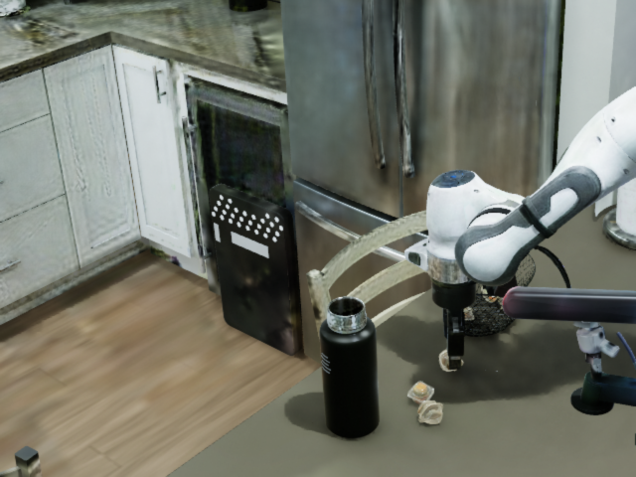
Query: The black wire basket at 504,327 is how far from the camera?
Result: 2.04 m
Query: Depth check: is the wooden chair at 321,290 in front of the small plastic container at 425,411 from the camera's point of view? Yes or no?
Result: no
Query: Is the silver paper towel holder at 609,226 nearer the camera than the black flat panel at 259,313, or is it the reverse?
Result: the silver paper towel holder
